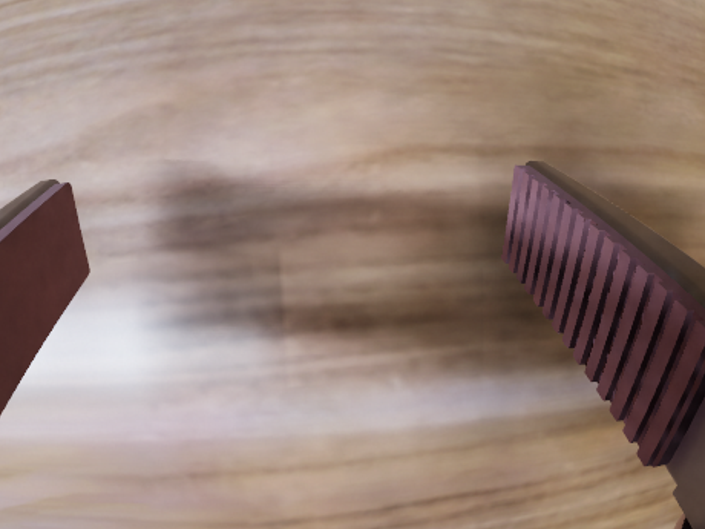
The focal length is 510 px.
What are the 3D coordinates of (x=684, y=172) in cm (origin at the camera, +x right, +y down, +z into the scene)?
(10.3, -3.1, 13.6)

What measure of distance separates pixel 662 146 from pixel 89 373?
0.175 meters

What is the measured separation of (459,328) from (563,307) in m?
0.055

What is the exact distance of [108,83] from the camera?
11.5 centimetres

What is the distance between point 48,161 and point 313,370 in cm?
8.7

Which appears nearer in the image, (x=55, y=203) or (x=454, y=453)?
(x=55, y=203)

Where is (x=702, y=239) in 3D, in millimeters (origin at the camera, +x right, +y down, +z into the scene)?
(112, -11, 138)

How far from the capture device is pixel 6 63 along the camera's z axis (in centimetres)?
11.0

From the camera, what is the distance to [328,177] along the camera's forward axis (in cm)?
12.3

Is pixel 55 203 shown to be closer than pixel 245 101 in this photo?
Yes

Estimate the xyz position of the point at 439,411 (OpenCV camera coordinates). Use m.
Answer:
(0.023, 0.038, 0.130)

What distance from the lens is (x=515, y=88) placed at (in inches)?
5.04

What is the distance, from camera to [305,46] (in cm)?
12.1

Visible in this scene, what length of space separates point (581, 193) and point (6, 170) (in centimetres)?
13.2

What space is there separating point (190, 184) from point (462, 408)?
90 millimetres

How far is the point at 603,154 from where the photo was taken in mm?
132

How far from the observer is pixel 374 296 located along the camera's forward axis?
0.126 meters

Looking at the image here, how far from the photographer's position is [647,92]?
0.133 m

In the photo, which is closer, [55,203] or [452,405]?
[55,203]

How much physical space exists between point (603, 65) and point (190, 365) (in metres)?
0.141

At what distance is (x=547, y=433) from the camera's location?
134 millimetres
